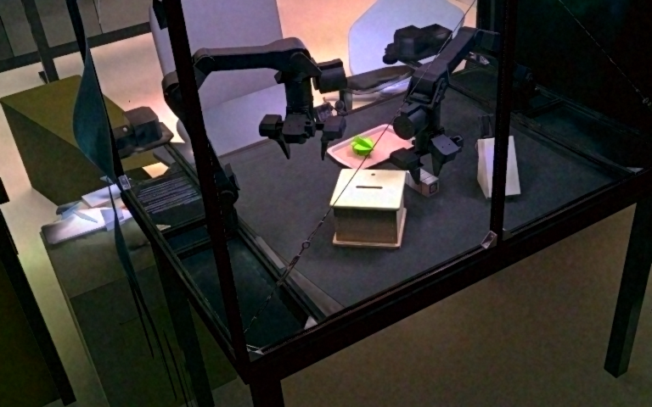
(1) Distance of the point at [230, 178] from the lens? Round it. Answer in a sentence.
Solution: The depth at the point at [230, 178] is 1.6 meters.
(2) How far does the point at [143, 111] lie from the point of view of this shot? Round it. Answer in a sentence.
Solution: Looking through the camera, the point at [143, 111] is about 2.0 meters away.
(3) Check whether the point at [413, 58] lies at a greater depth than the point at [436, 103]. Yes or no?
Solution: yes
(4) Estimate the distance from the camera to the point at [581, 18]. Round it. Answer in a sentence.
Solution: The z-distance from the camera to the point at [581, 18] is 2.0 meters.
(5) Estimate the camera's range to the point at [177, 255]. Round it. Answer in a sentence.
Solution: The distance between the lens and the point at [177, 255] is 1.6 meters.
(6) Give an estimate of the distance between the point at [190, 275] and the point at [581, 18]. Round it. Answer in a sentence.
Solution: A string stretched from the point at [190, 275] to the point at [581, 18] would measure 1.3 meters.
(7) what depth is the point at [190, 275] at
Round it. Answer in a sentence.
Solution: In camera coordinates, the point at [190, 275] has a depth of 1.6 meters.
